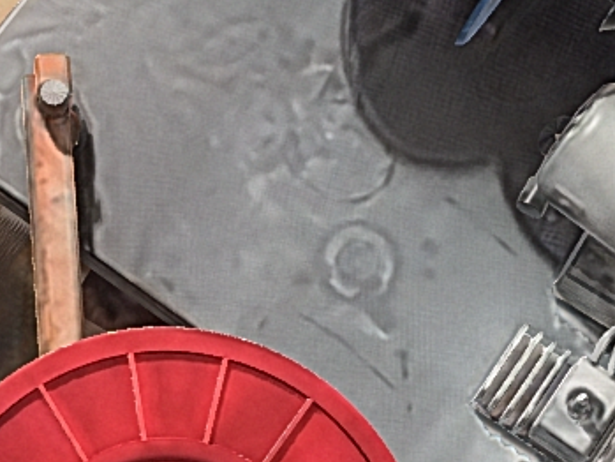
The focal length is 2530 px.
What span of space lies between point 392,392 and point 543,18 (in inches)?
8.48

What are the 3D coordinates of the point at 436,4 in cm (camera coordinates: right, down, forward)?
(6.6, -11.7, 131.1)

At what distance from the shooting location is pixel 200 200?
49.92 inches

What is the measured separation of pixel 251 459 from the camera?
926 mm

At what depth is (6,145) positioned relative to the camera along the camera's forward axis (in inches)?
49.74

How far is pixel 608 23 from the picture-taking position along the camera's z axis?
3.941 feet

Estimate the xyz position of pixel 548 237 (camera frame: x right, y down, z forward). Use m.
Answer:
(0.123, 0.003, 1.285)

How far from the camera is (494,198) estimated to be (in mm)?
1287

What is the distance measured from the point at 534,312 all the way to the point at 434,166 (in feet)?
0.297

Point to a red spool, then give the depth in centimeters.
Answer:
(115, 402), 91.9 centimeters

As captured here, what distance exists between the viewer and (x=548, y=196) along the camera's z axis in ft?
3.995

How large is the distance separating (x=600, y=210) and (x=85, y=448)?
14.74 inches

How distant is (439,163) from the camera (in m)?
1.288

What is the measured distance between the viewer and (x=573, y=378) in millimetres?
1237
